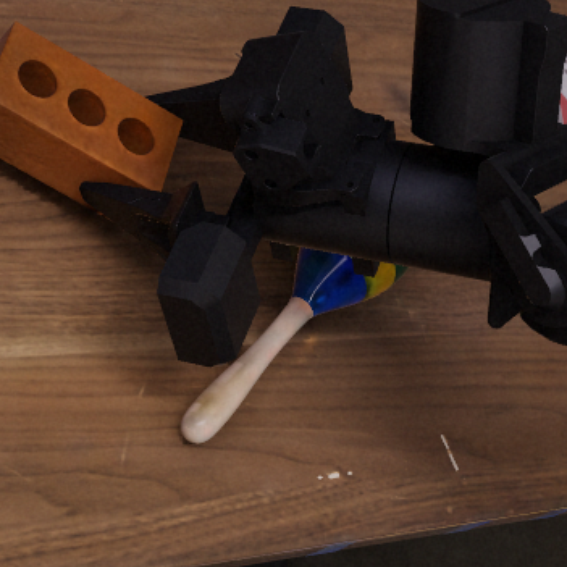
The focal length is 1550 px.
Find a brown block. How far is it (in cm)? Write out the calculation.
Pixel: (71, 141)
Opposite edges: (41, 180), (101, 73)
Apparent span = √((101 − 41)² + (180 − 73)²) = 123 px
Physical span ≈ 6.1 cm
Distance = focal length × physical span ÷ apparent span = 1550 × 6.1 ÷ 123 = 76.9 cm
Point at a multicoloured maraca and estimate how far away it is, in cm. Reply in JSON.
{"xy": [312, 288], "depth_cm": 81.0}
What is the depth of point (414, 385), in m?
0.866
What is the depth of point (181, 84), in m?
0.866
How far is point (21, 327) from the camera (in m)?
0.743
